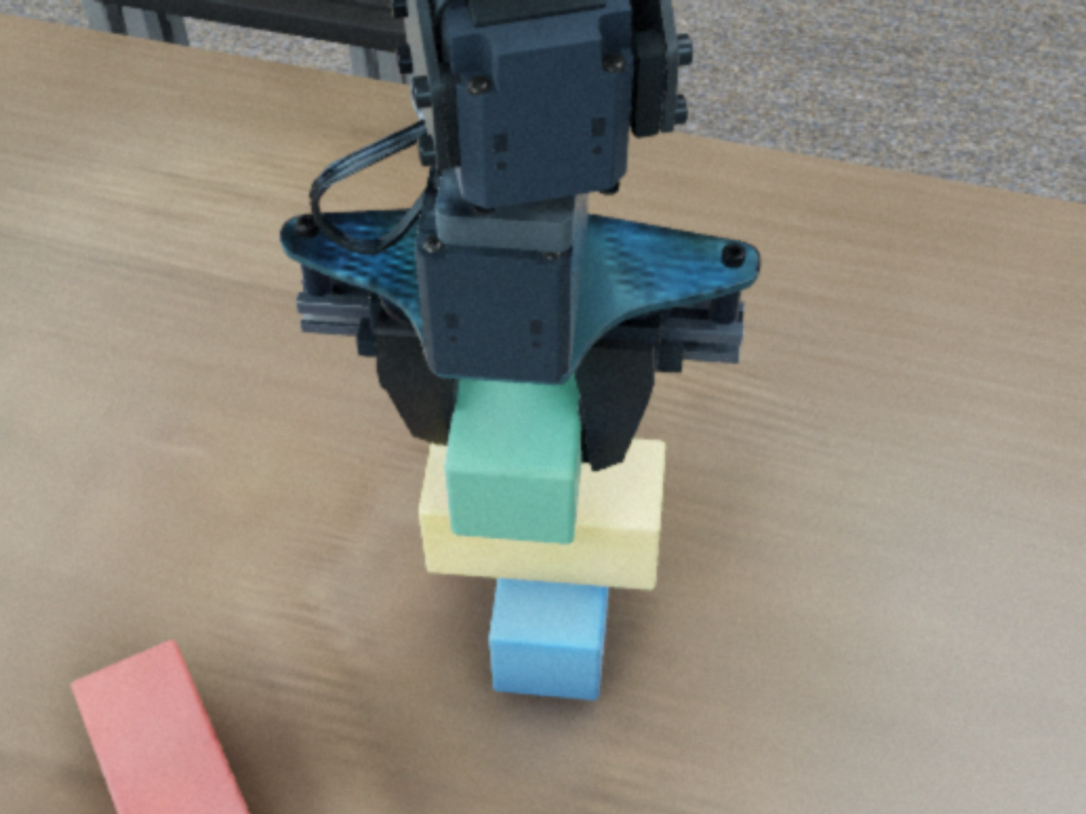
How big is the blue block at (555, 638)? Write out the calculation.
True size ≈ 3.0 cm
Opposite edges: (490, 633), (603, 643)
Apparent size = √((603 - 490)² + (643 - 633)²) = 113 px
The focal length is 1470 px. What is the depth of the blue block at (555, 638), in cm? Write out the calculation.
Depth = focal length × true size / apparent size = 1470 × 3.0 / 113 = 39.0 cm
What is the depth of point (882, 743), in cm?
39.7
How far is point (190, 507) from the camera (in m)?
0.46
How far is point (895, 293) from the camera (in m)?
0.49
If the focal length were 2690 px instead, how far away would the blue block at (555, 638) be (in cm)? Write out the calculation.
Depth = focal length × true size / apparent size = 2690 × 3.0 / 113 = 71.4 cm
